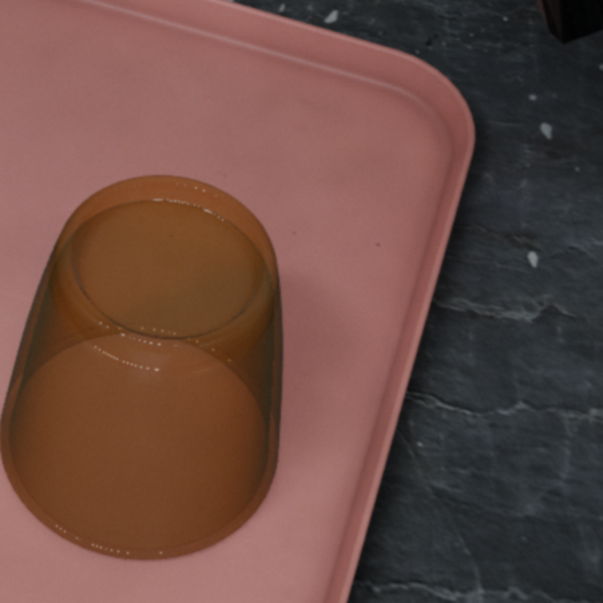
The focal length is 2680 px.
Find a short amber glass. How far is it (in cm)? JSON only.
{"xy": [191, 376], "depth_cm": 73.2}
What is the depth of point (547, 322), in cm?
87.0
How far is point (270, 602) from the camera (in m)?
0.788
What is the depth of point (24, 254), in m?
0.852
